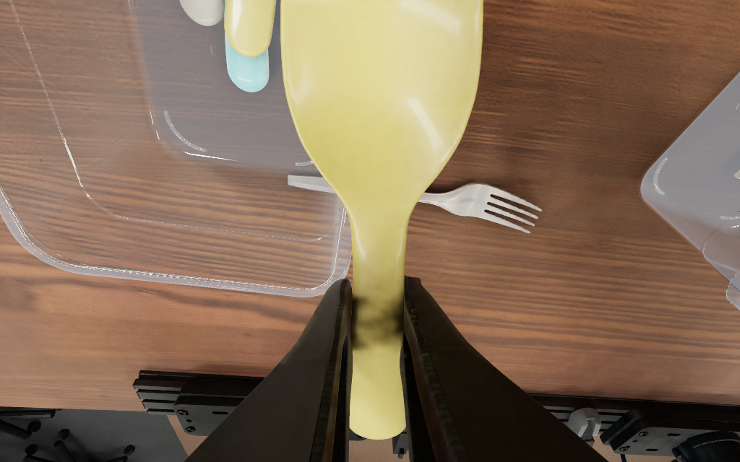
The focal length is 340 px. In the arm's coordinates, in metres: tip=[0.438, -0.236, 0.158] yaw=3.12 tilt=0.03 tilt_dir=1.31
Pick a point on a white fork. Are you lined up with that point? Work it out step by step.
White fork: pixel (455, 201)
Going straight down, the gripper lands at: (370, 123)
Error right in the picture ≈ 0.056 m
Error up in the picture ≈ -0.050 m
Picture right, in the arm's axes = (cos(yaw), sin(yaw)) = (cos(3.12), sin(3.12)) = (-1.000, 0.022)
Picture up, in the arm's axes = (-sin(yaw), cos(yaw)) = (-0.022, -1.000)
Move = error right × picture right + error up × picture up = 0.056 × (-1.000, 0.022) + (-0.050) × (-0.022, -1.000) = (-0.055, 0.051) m
Target = tip + move = (0.438, -0.236) + (-0.055, 0.051) = (0.383, -0.185) m
Distance to move = √((-0.055)² + 0.051²) = 0.075 m
Lined up (within 0.02 m)? 0.075 ≥ 0.02, so no
